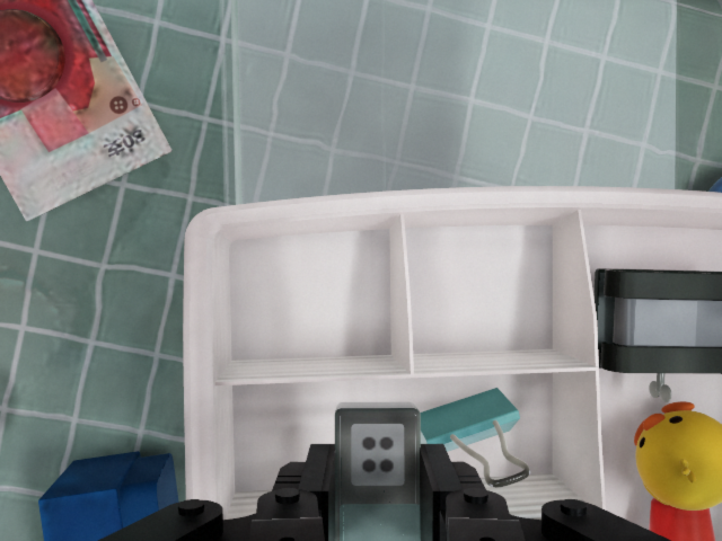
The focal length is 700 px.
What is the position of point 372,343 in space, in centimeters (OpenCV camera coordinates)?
(0.4, 2.5, 24.3)

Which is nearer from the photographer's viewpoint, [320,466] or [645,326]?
[320,466]

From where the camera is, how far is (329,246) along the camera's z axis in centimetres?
24.0

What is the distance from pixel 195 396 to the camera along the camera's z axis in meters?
0.197

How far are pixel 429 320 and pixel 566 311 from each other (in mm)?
46

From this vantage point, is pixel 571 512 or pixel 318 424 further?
pixel 318 424

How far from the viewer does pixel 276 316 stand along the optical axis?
238 millimetres

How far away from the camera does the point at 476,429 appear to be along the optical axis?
0.229 m

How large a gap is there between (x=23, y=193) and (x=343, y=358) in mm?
263

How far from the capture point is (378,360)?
0.234 m

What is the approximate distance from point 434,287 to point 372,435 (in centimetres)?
7.9

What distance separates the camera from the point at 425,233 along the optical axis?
0.243 m

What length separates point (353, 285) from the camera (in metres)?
0.241

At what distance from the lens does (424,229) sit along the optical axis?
0.798 ft

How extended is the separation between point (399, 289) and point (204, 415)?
0.071m

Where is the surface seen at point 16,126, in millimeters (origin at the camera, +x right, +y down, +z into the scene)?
(-197, -82, 403)

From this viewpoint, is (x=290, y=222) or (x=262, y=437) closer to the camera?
(x=290, y=222)
